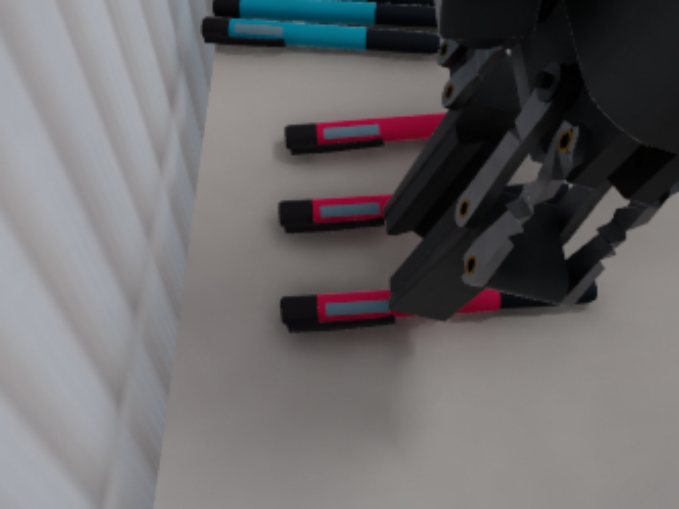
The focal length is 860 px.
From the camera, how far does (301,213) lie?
0.35 m

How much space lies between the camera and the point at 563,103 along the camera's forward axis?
0.22 m

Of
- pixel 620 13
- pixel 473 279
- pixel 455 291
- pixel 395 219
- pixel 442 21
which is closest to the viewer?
pixel 620 13

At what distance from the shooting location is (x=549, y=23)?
0.771ft

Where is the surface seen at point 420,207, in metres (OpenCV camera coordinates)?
(0.029, -0.017, 0.305)

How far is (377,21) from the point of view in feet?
1.37

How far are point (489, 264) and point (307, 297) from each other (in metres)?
0.11

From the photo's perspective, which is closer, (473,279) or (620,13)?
(620,13)

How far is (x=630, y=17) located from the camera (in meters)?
0.18

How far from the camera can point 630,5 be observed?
0.609 feet

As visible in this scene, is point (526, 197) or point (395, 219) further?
point (395, 219)

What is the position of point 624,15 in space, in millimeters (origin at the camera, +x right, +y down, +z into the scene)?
(62, -52, 187)

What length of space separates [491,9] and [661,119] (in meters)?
0.05

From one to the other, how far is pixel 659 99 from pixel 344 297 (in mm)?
160

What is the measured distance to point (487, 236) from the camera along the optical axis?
9.17 inches

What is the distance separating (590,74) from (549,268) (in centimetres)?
6.4

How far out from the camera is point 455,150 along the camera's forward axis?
27.8 cm
